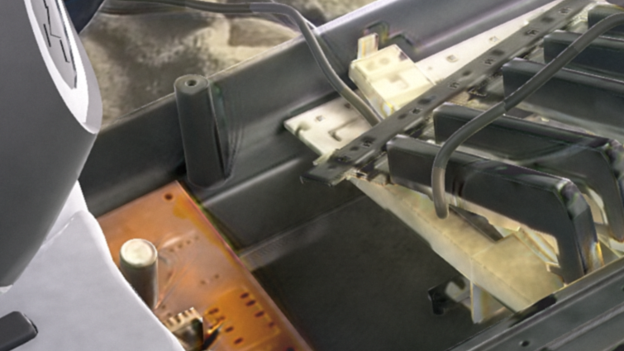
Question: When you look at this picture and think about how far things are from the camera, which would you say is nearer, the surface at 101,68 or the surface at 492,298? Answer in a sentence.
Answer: Weighing the surface at 101,68 against the surface at 492,298 for camera distance, the nearer is the surface at 492,298.

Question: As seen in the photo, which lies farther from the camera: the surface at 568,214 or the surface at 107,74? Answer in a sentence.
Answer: Looking at the surface at 568,214 and the surface at 107,74, the one further back is the surface at 107,74.

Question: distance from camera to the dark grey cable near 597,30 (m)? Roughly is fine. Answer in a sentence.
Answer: The image puts the dark grey cable near 597,30 at a depth of 0.85 metres.

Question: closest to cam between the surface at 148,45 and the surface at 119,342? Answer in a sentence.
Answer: In this photo, of the surface at 148,45 and the surface at 119,342, the one closer to the camera is the surface at 119,342.

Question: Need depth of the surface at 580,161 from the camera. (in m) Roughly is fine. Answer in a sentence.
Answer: The z-distance from the camera to the surface at 580,161 is 0.84 metres.

